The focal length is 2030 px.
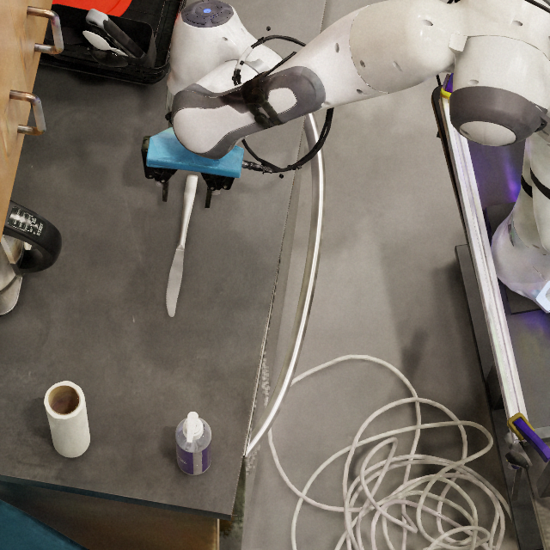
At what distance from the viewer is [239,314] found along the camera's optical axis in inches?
113.66

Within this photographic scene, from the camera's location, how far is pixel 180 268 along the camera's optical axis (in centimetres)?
290.4

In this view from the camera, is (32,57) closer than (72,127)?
Yes

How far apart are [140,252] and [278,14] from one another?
0.432 m

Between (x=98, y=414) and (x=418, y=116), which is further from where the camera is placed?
(x=418, y=116)

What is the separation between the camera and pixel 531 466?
2.923m

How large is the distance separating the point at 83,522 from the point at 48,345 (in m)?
0.349

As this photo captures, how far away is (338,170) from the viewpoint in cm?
390.0

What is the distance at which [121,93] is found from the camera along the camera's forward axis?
2.997m

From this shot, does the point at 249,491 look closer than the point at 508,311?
No

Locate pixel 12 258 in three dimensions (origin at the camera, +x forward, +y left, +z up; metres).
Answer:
(2.801, 0.363, 0.023)

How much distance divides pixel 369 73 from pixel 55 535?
3.242 feet

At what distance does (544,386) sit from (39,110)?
991mm

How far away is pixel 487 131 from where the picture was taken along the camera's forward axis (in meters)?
2.368

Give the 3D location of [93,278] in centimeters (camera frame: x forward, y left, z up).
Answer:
(289.9, 26.0, -0.4)

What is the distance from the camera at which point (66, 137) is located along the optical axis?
297.1 cm

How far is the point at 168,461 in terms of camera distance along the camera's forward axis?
9.227ft
